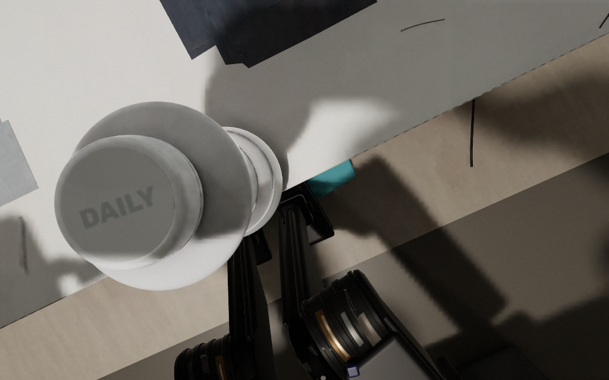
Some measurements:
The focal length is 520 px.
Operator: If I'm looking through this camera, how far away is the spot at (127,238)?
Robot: I'd say 147 mm.
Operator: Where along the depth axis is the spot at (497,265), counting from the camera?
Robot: Around 1090 mm.
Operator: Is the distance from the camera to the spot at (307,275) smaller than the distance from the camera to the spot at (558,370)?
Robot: Yes.
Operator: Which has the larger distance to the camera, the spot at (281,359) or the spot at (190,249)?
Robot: My answer is the spot at (281,359).
